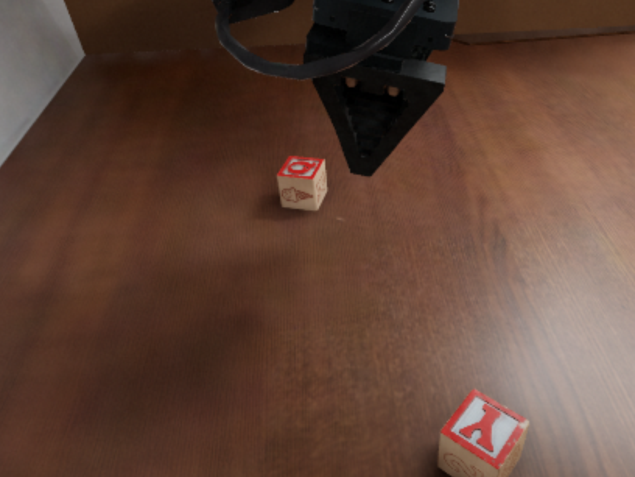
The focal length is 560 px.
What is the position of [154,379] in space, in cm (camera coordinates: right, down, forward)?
(-9.1, 8.0, 32.6)

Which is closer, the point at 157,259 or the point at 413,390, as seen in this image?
the point at 413,390

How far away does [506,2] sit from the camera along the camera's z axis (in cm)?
67.6

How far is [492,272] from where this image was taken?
36.5cm

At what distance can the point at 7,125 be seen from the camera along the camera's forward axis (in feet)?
1.803

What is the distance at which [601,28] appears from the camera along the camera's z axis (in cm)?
68.6

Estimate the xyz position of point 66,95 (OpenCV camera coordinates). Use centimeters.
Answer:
(-27.5, -15.7, 64.6)

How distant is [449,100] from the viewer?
22.37 inches

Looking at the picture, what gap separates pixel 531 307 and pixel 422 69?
0.167m

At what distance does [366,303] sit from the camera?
35.5 centimetres

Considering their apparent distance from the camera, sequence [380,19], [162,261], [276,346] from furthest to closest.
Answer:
[162,261], [276,346], [380,19]

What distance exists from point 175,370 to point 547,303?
0.751 ft

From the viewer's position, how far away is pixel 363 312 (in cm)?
34.9

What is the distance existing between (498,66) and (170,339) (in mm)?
484

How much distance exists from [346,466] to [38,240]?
299 millimetres

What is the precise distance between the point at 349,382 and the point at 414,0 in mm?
200

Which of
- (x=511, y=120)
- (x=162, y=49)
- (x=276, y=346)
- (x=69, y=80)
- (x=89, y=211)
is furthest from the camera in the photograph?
(x=162, y=49)

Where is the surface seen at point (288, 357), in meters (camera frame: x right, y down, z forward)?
(-0.016, 0.069, 0.327)

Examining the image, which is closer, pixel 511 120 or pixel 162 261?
pixel 162 261

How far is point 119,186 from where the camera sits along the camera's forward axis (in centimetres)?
49.0

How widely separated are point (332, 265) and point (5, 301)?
21.6 cm

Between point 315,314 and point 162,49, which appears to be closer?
point 315,314

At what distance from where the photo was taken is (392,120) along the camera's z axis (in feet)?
0.950
